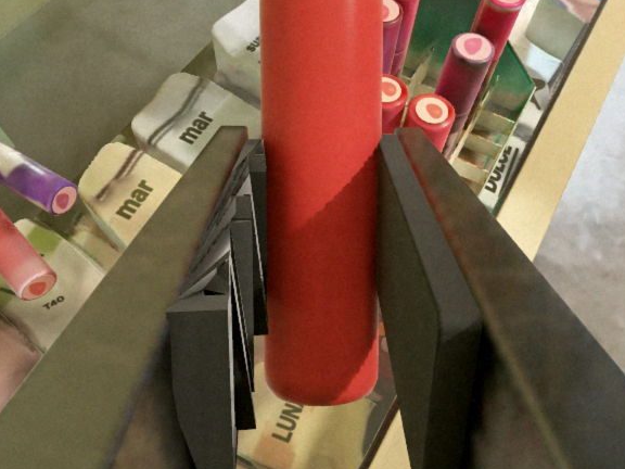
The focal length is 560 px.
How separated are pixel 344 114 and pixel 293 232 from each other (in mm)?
17

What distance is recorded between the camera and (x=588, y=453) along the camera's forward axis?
0.027m

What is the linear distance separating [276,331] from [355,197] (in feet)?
0.070

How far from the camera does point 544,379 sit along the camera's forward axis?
3.2cm

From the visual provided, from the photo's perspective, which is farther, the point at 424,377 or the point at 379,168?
the point at 379,168

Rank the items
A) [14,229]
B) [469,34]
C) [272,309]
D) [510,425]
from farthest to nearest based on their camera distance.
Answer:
[14,229] → [469,34] → [272,309] → [510,425]

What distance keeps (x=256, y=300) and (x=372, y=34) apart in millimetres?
37

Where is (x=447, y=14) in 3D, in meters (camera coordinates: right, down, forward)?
(0.069, -0.112, 0.283)

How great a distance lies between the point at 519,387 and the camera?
0.031 meters

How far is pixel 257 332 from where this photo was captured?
0.070 meters

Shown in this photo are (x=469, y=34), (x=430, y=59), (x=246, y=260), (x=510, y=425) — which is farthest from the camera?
(x=430, y=59)

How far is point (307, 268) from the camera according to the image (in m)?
0.074

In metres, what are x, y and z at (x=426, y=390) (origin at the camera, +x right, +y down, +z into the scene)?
(0.009, 0.012, 0.043)

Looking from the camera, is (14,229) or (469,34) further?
(14,229)

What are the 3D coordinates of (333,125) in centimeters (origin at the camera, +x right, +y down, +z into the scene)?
(0.3, -1.4, 7.1)

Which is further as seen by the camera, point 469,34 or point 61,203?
point 61,203

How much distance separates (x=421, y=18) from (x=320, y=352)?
0.260 metres

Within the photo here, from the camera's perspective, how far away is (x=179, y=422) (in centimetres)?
4.0

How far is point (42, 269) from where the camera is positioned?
0.791 feet

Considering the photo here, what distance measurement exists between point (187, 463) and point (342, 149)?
0.043 metres

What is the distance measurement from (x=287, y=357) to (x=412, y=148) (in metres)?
0.033

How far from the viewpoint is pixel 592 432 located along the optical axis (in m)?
0.028

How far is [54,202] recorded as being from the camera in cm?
26.0
